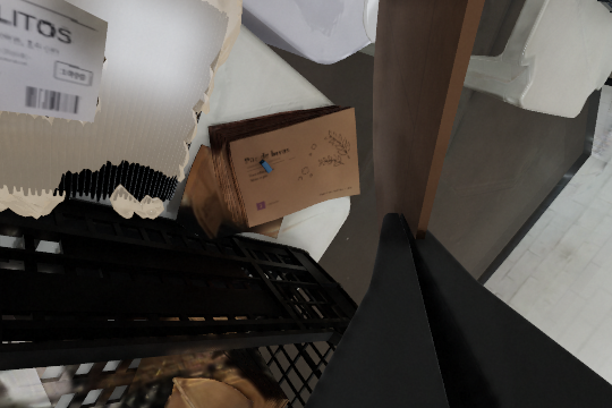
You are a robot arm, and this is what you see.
Prompt: i need the depth for the flat brown packet @ (207, 217)
Round it.
Response: ~16 inches.

Prompt: Before grasping the flat brown packet @ (207, 217), does the gripper need to go left?
Response: Yep.

